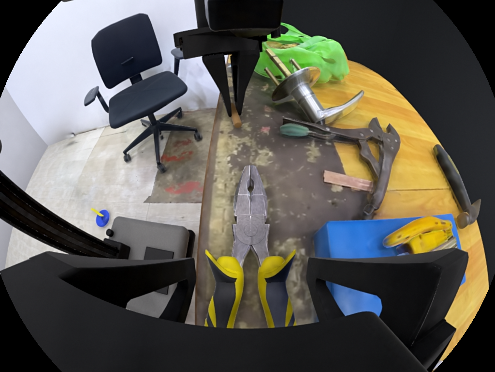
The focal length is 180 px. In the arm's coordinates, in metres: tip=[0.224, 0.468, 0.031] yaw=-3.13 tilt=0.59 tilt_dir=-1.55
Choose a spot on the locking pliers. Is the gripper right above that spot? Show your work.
Locking pliers: at (340, 135)
Where the gripper would land: (250, 274)
Error right in the image ≈ 0.098 m
Error up in the image ≈ 0.129 m
Image right, in the arm's axes = (cos(yaw), sin(yaw)) = (cos(-3.13), sin(-3.13)) = (-1.000, -0.012)
Image up, in the arm's axes = (-sin(yaw), cos(yaw)) = (0.012, -1.000)
Move = error right × image right + error up × image up = 0.098 × (-1.000, -0.012) + 0.129 × (0.012, -1.000) = (-0.096, -0.130) m
Target = tip + move = (0.224, 0.468) + (-0.096, -0.130) = (0.128, 0.338) m
Length of the move = √((-0.096)² + (-0.130)²) = 0.162 m
Lined up (within 0.02 m)? 0.162 ≥ 0.02, so no
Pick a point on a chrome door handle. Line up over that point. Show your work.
Chrome door handle: at (303, 93)
Where the gripper would land: (250, 274)
Error right in the image ≈ 0.061 m
Error up in the image ≈ 0.174 m
Image right, in the arm's axes = (cos(yaw), sin(yaw)) = (cos(-3.13), sin(-3.13)) = (-1.000, -0.012)
Image up, in the arm's axes = (-sin(yaw), cos(yaw)) = (0.012, -1.000)
Move = error right × image right + error up × image up = 0.061 × (-1.000, -0.012) + 0.174 × (0.012, -1.000) = (-0.059, -0.175) m
Target = tip + move = (0.224, 0.468) + (-0.059, -0.175) = (0.165, 0.293) m
Length of the move = √((-0.059)² + (-0.175)²) = 0.185 m
Lined up before the move (within 0.02 m)? 0.185 ≥ 0.02, so no
